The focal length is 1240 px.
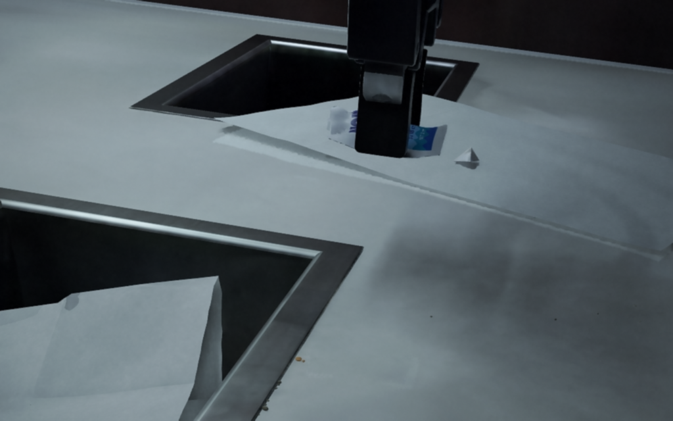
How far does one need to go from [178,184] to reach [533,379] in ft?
0.816

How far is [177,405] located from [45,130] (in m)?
0.313

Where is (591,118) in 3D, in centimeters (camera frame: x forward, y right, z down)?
(85.9, 17.6, -6.4)

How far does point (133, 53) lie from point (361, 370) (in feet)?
1.763

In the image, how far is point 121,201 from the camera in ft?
1.970

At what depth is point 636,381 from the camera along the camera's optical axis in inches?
18.01

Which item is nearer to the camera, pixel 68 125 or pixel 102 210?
pixel 102 210

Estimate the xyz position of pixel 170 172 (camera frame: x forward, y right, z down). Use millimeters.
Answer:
(652, -87, -20)

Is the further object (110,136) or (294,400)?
(110,136)

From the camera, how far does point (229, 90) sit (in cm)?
92.1

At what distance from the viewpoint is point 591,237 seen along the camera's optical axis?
0.612 metres

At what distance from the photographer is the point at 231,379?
42.7 cm

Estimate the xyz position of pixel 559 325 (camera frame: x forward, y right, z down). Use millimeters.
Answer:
(502, 90, 46)

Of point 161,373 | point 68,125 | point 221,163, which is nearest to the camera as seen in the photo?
point 161,373

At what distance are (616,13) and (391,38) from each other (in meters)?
0.616

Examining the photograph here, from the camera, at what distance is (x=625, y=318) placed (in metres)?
0.515

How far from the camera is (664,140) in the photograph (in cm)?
81.6

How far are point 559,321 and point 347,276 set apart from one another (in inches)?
3.60

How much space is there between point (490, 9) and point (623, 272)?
541 millimetres

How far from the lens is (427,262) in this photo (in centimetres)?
55.8

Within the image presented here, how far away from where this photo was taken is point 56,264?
0.586 meters

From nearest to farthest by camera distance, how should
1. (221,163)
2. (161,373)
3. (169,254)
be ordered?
(161,373) → (169,254) → (221,163)

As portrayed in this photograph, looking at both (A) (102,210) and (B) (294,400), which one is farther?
(A) (102,210)
